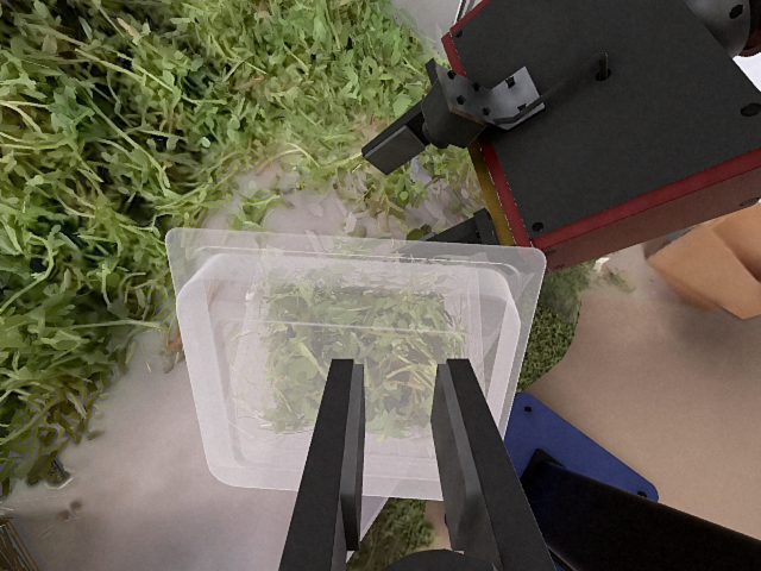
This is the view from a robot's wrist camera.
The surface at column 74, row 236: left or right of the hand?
Looks like left.
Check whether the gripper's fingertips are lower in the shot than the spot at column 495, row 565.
No.
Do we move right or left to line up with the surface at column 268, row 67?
Pretty sure it's left.
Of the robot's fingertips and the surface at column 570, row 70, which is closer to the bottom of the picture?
The robot's fingertips are closer to the bottom edge than the surface at column 570, row 70.
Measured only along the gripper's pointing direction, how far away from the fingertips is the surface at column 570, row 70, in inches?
3.7 inches or so.
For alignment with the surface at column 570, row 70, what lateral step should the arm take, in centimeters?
Maybe 7.8 centimeters to the right.
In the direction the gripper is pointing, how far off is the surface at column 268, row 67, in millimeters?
273 millimeters or so.
